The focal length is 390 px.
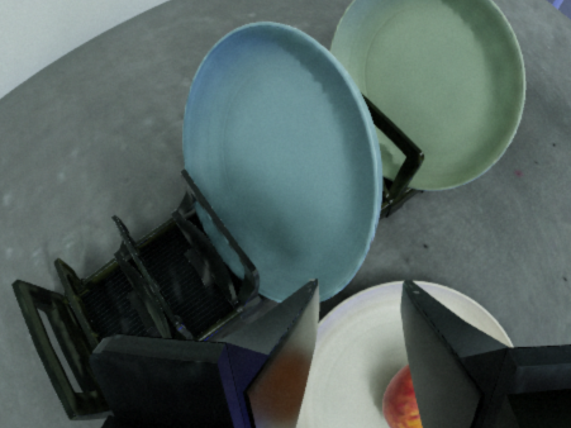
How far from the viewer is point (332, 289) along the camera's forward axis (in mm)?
245

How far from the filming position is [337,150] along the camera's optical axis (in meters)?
0.237

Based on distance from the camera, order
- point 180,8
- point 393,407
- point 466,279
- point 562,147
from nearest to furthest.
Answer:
point 393,407 < point 466,279 < point 562,147 < point 180,8

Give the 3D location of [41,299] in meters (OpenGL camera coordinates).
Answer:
(-0.204, -0.063, -0.274)

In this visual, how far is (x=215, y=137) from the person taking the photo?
1.069 feet

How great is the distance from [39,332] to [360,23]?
0.378 metres

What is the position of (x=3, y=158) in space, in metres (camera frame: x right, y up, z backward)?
(-0.362, 0.078, -0.408)

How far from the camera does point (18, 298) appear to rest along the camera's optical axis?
0.249m

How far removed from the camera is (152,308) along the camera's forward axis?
299 mm

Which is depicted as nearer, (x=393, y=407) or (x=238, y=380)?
(x=238, y=380)

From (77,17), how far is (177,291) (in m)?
0.431

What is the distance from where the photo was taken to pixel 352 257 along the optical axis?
0.243m

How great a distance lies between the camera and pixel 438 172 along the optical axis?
330 millimetres

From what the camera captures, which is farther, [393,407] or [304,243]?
[304,243]

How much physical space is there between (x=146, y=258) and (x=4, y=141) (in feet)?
0.978

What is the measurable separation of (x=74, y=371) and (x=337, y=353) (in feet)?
0.716

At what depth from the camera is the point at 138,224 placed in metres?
0.361
